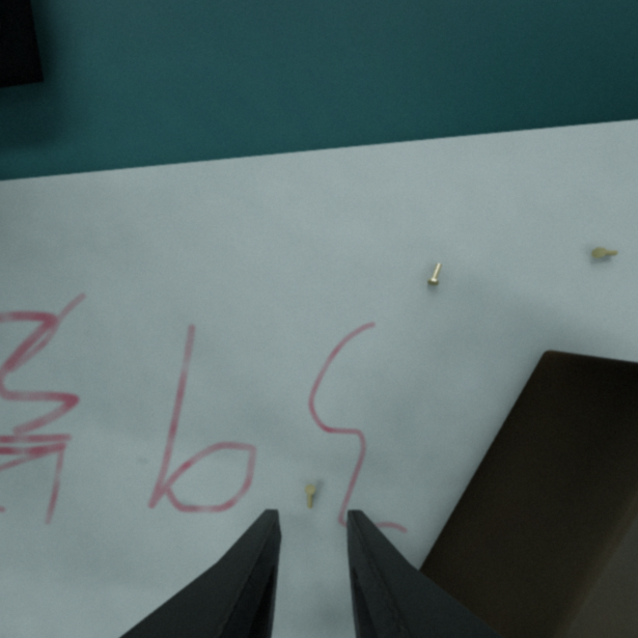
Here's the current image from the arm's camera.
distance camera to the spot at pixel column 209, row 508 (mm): 107
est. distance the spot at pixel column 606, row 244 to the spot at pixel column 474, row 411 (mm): 93
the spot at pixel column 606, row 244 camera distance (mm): 110
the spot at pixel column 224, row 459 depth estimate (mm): 107
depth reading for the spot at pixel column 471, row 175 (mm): 108
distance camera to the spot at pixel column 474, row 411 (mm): 110
